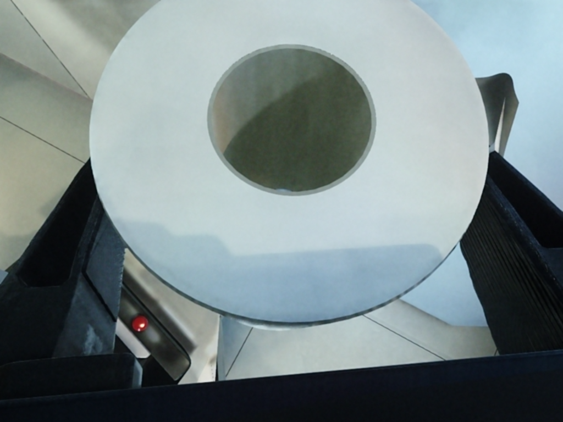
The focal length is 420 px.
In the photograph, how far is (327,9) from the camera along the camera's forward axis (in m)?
0.102

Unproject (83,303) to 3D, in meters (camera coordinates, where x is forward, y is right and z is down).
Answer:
(0.078, -0.037, 0.017)

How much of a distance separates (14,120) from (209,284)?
1452mm

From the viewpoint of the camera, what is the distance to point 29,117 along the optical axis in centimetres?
126.8

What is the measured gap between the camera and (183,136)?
9.1 centimetres

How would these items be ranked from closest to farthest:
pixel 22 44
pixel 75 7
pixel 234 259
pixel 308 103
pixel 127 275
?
pixel 234 259 → pixel 308 103 → pixel 75 7 → pixel 127 275 → pixel 22 44

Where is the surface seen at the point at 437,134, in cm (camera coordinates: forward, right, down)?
(9.4, 3.5, -1.7)

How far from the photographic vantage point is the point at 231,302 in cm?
8.2

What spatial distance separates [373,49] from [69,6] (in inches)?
30.91

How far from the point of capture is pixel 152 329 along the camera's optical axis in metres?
0.857

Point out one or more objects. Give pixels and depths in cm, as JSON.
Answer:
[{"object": "white paper roll", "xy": [178, 184], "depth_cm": 8.8}]

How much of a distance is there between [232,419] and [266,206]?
1.79 inches

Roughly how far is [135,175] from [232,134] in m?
0.040

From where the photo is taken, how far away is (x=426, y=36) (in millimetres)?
101

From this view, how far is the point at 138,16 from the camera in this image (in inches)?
24.36

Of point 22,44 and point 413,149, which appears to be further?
point 22,44

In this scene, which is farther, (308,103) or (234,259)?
(308,103)

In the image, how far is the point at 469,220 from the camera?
89 millimetres
